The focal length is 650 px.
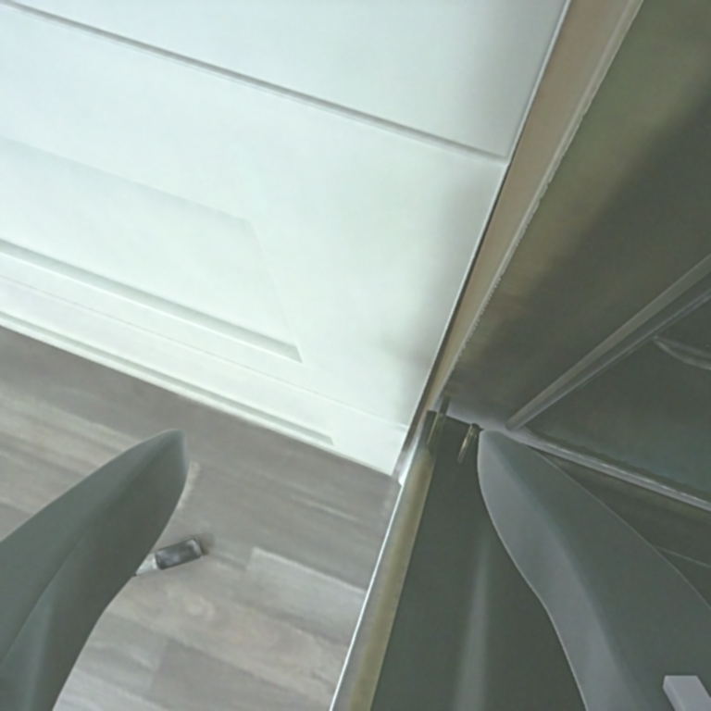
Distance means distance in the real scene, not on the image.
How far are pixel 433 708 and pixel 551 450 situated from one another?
0.775 feet

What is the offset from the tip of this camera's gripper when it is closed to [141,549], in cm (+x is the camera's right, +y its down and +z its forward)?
(-4.3, 1.8, -2.7)

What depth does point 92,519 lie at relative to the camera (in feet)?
0.42

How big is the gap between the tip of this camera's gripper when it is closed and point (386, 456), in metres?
0.42

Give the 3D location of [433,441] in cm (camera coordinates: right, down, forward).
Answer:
(5.1, 5.6, 42.4)

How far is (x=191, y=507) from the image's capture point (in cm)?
78.3

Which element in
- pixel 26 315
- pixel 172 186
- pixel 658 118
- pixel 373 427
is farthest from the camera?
pixel 26 315

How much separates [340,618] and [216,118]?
70.4cm

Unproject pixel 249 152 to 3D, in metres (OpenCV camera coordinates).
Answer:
(-0.025, -0.048, 0.151)

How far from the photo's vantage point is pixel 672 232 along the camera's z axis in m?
0.17

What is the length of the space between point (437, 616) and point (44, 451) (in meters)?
0.65

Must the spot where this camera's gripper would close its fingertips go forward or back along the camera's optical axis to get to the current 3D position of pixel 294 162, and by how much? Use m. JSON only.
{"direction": "back", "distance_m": 0.026}

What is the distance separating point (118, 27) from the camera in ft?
0.41

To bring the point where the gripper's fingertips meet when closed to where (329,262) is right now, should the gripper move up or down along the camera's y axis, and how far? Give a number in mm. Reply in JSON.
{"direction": "up", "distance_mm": 55}

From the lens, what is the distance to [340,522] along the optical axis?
0.78 m

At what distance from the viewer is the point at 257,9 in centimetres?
10.6

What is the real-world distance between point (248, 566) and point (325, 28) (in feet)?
2.42

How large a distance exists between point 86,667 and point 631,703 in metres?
0.80

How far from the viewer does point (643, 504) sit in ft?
1.42

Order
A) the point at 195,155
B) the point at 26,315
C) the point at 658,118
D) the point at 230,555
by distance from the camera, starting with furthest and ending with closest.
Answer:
the point at 230,555 → the point at 26,315 → the point at 195,155 → the point at 658,118

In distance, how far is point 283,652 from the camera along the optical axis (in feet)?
2.43

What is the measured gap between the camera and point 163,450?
15.8cm

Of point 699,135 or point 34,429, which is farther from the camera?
point 34,429

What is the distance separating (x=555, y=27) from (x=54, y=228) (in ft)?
0.93

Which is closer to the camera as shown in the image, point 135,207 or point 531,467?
point 531,467

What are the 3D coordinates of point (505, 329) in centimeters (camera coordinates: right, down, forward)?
(6.5, -1.2, 28.2)
